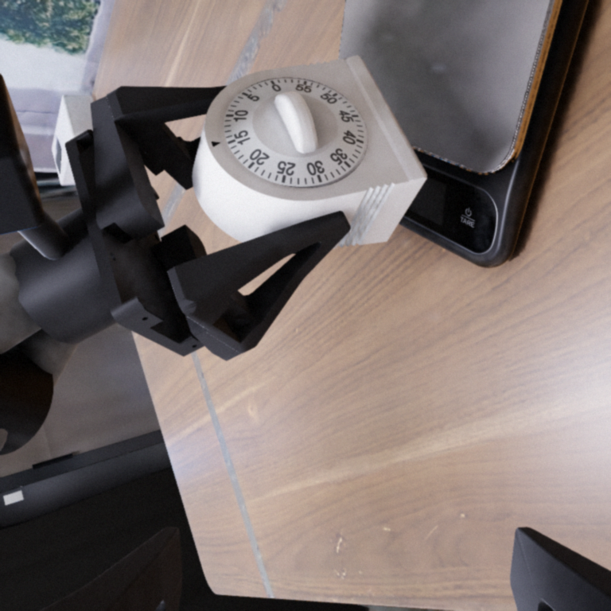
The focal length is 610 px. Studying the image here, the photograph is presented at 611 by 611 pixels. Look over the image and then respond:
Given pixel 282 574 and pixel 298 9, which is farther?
pixel 282 574

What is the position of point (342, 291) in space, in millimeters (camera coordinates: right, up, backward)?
(29, 11, -470)

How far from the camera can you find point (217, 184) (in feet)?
0.842

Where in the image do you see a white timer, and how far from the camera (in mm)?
(325, 130), 261 mm

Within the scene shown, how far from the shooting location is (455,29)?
299 millimetres

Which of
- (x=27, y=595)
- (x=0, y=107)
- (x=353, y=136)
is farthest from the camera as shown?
(x=27, y=595)

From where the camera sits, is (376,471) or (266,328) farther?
(376,471)

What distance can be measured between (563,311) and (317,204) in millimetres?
150

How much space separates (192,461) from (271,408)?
0.274 metres

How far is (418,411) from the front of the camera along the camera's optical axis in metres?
0.422

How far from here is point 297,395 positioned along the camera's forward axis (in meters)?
0.556

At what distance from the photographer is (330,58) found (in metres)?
0.432

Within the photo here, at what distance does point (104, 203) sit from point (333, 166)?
0.101m

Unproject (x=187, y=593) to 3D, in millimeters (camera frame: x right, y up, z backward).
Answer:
(-367, -896, -1888)

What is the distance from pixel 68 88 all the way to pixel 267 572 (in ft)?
2.418

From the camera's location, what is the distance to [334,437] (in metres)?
0.517

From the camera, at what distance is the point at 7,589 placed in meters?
1.692

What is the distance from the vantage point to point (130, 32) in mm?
734
